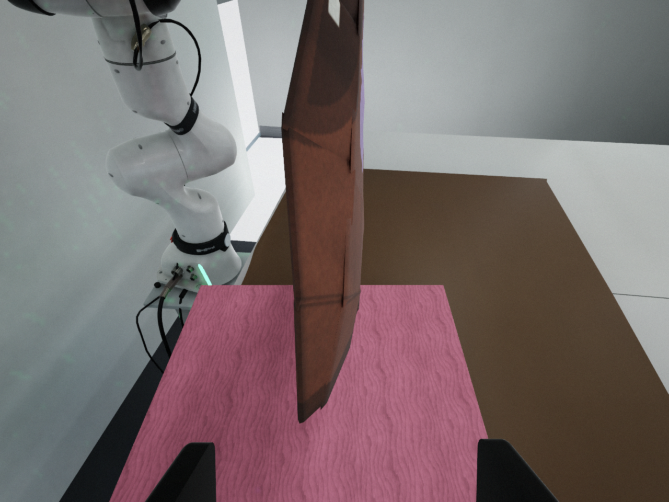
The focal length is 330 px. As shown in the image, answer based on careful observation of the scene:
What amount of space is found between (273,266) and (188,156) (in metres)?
0.299

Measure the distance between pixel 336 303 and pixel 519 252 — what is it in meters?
0.759

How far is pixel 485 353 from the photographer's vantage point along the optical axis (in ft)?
1.983

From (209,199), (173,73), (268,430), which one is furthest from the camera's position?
(209,199)

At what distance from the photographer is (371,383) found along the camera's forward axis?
46.3 cm

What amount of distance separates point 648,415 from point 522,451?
22.3 cm

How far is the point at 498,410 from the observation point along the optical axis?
1.740 ft

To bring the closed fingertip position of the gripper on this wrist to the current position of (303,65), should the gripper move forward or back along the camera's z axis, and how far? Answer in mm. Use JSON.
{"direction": "forward", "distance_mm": 62}

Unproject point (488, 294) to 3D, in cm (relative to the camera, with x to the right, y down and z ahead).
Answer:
(33.1, 9.4, 70.5)

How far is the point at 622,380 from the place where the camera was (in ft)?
1.842

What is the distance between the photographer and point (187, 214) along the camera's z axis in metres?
0.724

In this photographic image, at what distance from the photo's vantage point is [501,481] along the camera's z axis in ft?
0.220

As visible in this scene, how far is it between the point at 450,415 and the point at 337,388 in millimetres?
152

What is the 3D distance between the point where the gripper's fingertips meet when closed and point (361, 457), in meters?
0.369

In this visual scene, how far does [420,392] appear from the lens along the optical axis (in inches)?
17.78

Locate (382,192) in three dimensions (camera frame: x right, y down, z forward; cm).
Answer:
(14.7, -17.9, 100.7)

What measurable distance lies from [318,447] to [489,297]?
0.479 metres

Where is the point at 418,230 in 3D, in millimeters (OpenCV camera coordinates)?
(223, -55, 870)

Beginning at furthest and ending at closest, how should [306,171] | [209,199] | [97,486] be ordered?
1. [97,486]
2. [209,199]
3. [306,171]

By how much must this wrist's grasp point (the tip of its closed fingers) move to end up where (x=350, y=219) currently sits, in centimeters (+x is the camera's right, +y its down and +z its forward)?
(0.7, -7.3, 11.3)

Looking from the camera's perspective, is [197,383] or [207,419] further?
[197,383]

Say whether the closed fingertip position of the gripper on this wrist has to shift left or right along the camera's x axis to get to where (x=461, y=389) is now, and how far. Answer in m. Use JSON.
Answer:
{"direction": "right", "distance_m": 0.172}

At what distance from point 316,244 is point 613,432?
2.035 ft

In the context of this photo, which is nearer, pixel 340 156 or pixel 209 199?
pixel 340 156

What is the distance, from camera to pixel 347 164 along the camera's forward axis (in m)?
0.193

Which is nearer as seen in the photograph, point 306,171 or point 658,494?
point 306,171

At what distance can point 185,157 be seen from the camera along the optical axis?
2.139 feet
